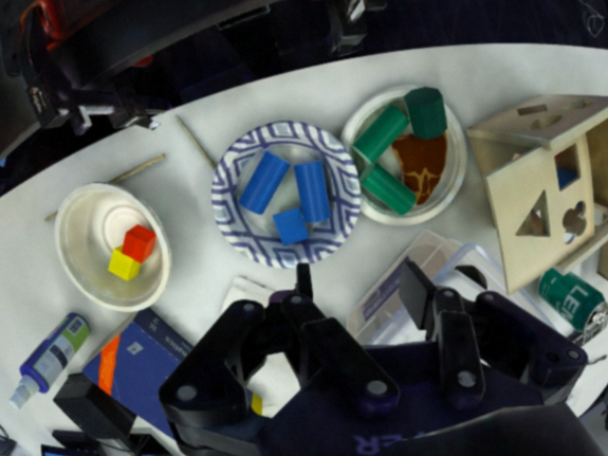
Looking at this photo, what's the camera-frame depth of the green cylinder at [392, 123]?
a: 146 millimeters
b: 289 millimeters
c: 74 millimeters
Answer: b
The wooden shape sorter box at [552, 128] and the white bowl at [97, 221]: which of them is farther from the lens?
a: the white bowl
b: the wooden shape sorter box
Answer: a
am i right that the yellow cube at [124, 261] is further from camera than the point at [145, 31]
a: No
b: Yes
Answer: b
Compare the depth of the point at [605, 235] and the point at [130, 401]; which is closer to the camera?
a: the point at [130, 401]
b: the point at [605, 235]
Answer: b
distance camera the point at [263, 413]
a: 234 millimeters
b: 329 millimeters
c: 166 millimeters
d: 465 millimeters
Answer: d
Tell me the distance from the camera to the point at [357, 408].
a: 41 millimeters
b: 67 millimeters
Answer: b
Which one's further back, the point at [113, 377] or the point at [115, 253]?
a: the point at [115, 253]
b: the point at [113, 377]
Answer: b
